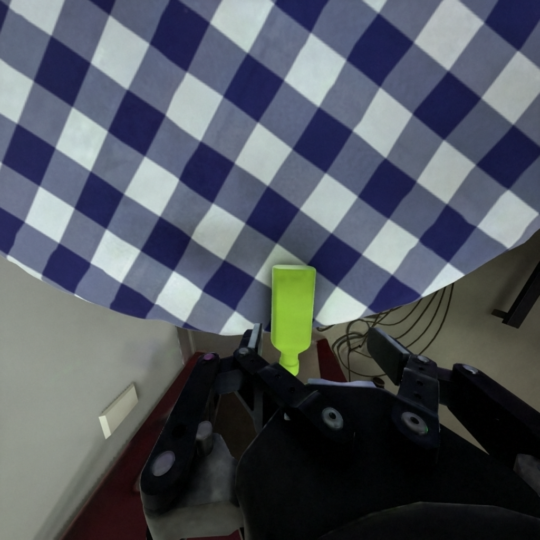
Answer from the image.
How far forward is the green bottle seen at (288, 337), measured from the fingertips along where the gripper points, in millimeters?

~12 millimeters

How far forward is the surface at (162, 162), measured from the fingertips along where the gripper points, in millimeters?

~38 millimeters

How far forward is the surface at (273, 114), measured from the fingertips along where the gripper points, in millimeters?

~42 millimeters

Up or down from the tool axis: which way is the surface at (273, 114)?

up

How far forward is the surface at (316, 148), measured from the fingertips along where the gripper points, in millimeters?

~43 millimeters

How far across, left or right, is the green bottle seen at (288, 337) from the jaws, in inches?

left: 0.8 inches

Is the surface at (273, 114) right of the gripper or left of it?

left

